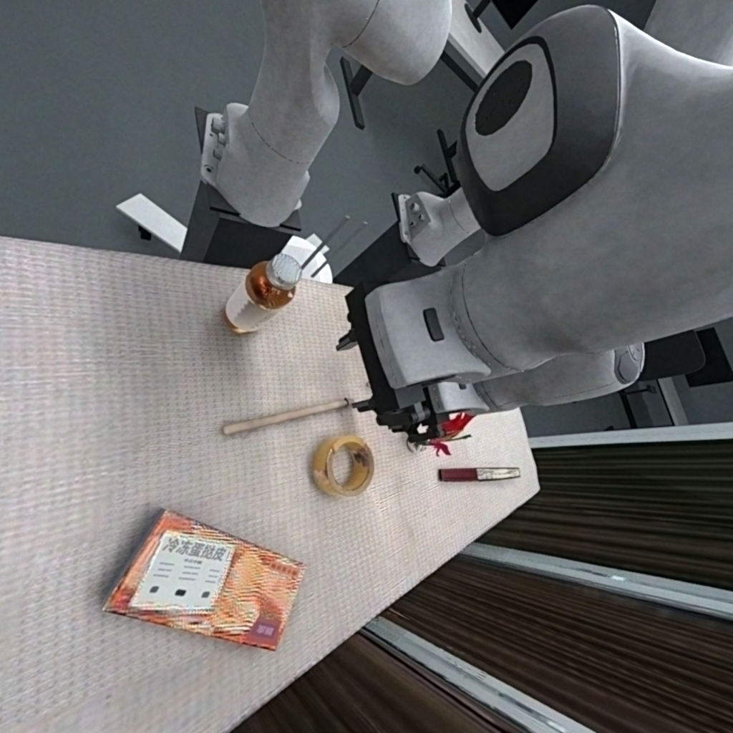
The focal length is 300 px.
Tell me how far into the scene the amber bottle near (x=248, y=313) sits, measured from the camera. -> Estimated at 423 millimetres.
Please tell me the depth of the wooden drumstick near (x=261, y=421) as seen from the camera. -> Looks like 459 millimetres.
Which is more close to camera, the dark red folded fan near (x=497, y=474) or the yellow tape roll near (x=355, y=485)? -> The yellow tape roll, I think.
How far is the amber bottle near (x=248, y=313) located from the yellow tape roll near (x=355, y=485)? -> Roughly 324 millimetres.
Please give distance of the wooden drumstick near (x=261, y=421) from the spot at (x=167, y=532). -> Roughly 172 millimetres.
